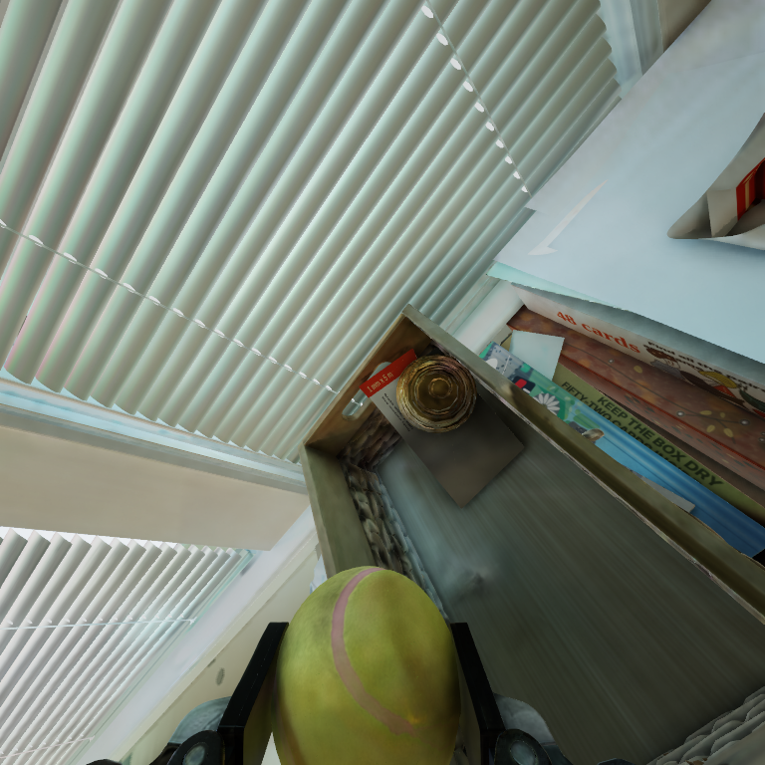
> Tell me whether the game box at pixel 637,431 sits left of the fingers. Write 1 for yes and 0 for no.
0
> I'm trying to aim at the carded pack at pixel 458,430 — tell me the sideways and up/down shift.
7.6cm to the right, then 6.0cm up
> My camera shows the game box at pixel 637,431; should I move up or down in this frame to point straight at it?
up
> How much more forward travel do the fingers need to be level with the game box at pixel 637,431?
11.4cm
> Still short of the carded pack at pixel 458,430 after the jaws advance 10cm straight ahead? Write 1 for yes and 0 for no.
1
